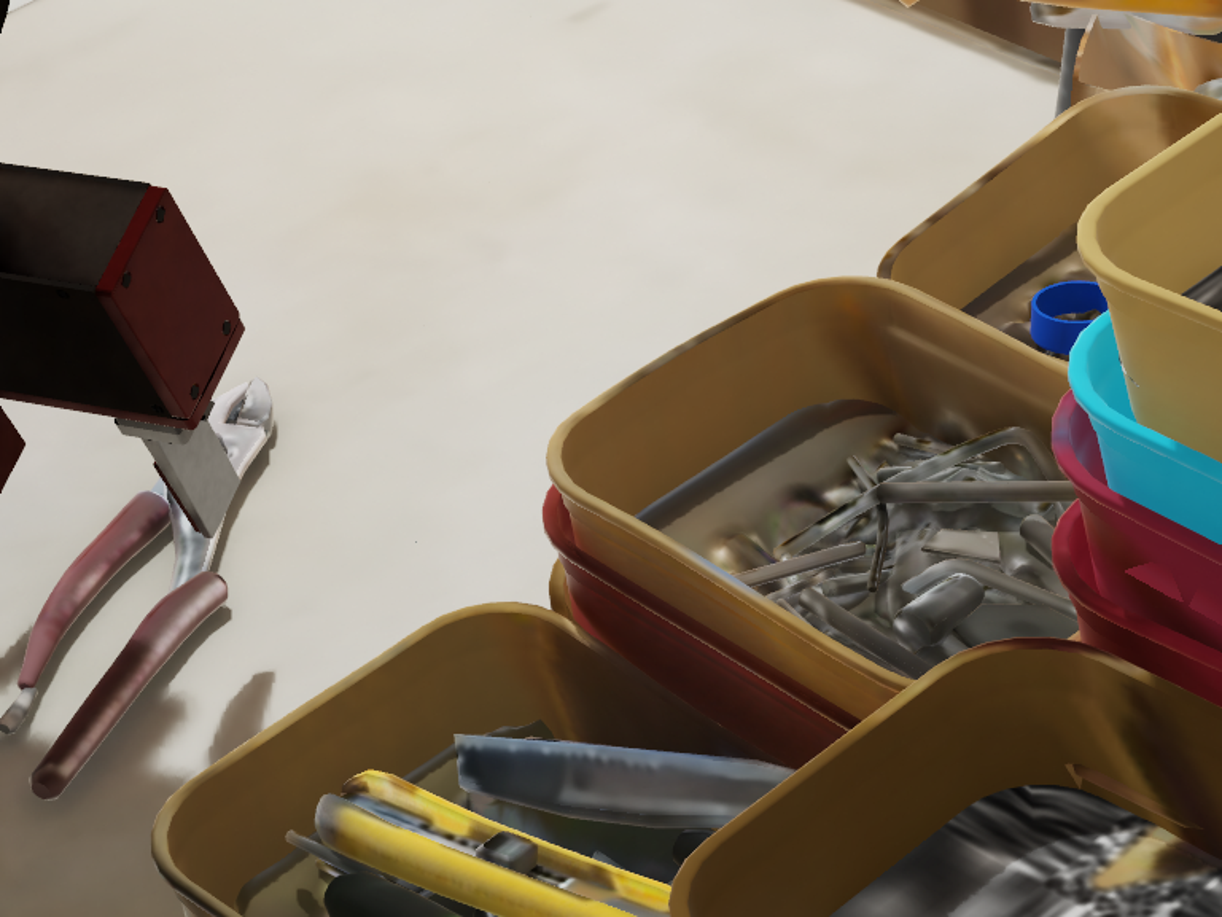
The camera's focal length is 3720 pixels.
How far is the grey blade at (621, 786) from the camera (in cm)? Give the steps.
True size ≈ 2.3 cm
Edges: (618, 822), (625, 748)
Apparent size = √((625 − 618)² + (822 − 748)²) = 74 px
Distance = focal length × true size ÷ apparent size = 3720 × 2.3 ÷ 74 = 115.6 cm
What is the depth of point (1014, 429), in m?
1.226
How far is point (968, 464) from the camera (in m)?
1.238
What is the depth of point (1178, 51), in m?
1.418
